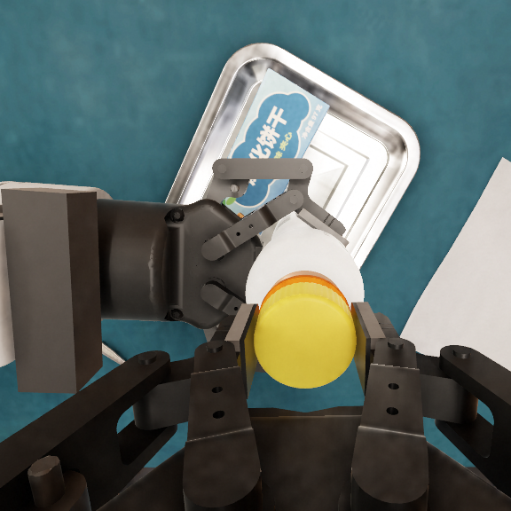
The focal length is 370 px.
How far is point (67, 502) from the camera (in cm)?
7.0
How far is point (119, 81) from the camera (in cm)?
32.9
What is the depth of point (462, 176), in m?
0.353
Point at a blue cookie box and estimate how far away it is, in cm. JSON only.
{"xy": [288, 131], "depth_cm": 29.5}
